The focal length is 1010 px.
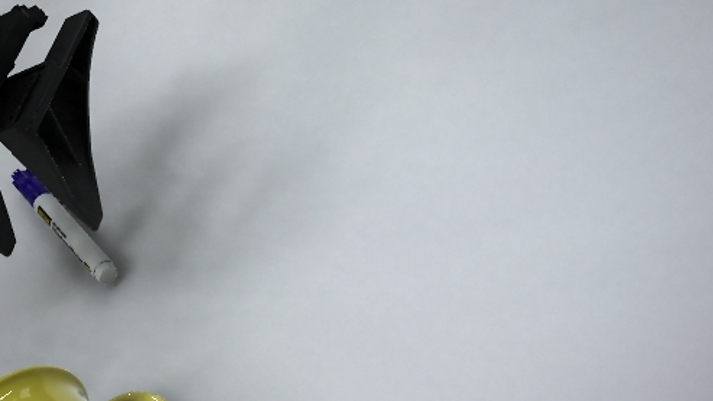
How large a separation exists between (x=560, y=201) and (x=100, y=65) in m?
0.382

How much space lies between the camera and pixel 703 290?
0.496 meters

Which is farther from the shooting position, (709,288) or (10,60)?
(10,60)

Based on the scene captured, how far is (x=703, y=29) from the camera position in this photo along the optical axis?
0.584 metres

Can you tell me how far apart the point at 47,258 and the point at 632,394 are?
386 mm

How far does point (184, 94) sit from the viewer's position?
70.7cm

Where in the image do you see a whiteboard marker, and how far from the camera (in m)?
(52, 210), 0.662 m

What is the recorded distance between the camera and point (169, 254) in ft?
2.059

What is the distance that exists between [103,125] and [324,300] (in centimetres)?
24.8

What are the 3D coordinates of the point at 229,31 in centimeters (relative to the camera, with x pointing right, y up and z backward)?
(-9.2, 12.3, -72.8)

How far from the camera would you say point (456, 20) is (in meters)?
0.655

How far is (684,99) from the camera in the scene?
0.562 m

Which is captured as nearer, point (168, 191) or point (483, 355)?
point (483, 355)

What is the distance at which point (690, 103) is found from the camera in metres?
0.559

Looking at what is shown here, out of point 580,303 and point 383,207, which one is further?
point 383,207

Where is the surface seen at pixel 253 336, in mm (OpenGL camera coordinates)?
(-58, -77, -571)

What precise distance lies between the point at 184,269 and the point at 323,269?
94 millimetres

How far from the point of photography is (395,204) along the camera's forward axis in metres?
0.589
